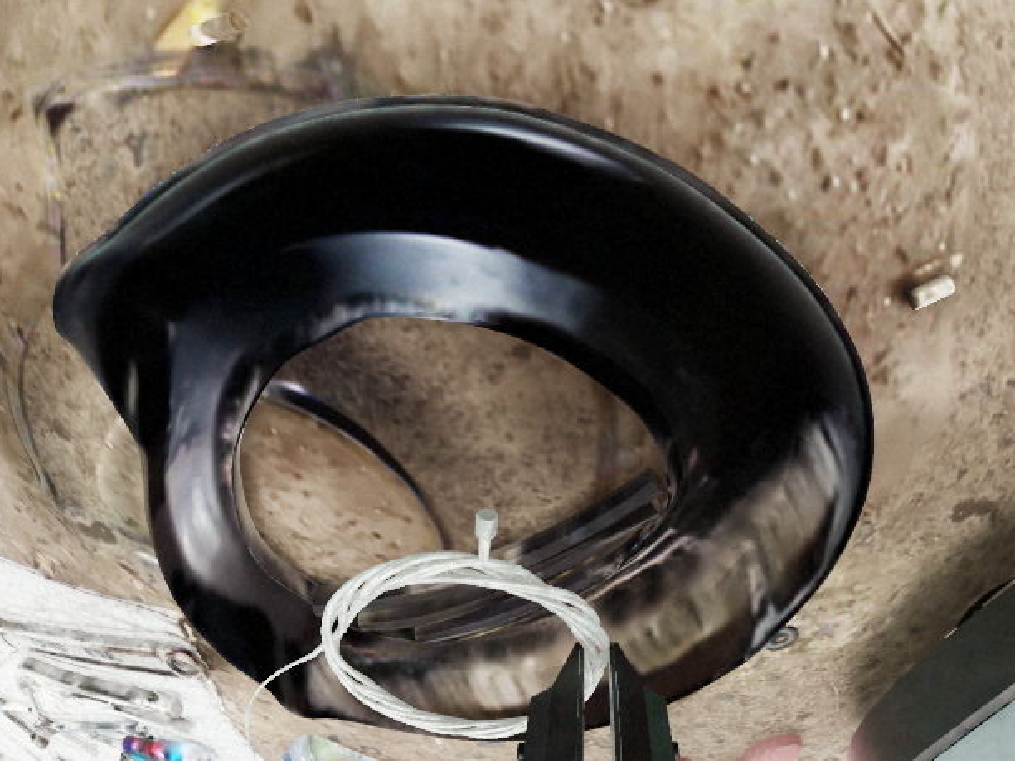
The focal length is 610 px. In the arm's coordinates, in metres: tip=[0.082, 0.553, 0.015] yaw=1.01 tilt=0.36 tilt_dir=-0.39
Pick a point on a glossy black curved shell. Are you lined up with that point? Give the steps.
Glossy black curved shell: at (709, 292)
Spot straight below the gripper: (583, 486)
Error right in the image ≈ 0.038 m
Error up in the image ≈ 0.082 m
Image right, in the arm's axes = (cos(yaw), sin(yaw)) = (cos(1.01), sin(1.01)) = (0.532, 0.847)
Image up, in the arm's axes = (-sin(yaw), cos(yaw)) = (-0.847, 0.532)
Move = error right · image right + error up · image up = 0.038 · (0.532, 0.847) + 0.082 · (-0.847, 0.532) = (-0.049, 0.076) m
Goal = tip + move = (0.082, 0.553) + (-0.049, 0.076) = (0.033, 0.629) m
Distance to move = √((-0.049)² + 0.076²) = 0.090 m
Lined up (within 0.02 m)? 0.090 ≥ 0.02, so no
